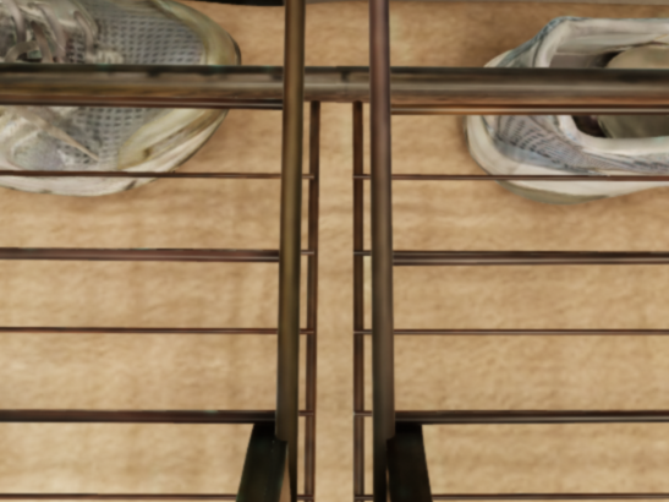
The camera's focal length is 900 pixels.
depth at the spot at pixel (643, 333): 0.34 meters
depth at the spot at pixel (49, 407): 0.47 meters
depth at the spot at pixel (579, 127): 0.47 meters
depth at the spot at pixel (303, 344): 0.48 meters
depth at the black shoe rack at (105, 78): 0.35 meters
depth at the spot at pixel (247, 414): 0.17 meters
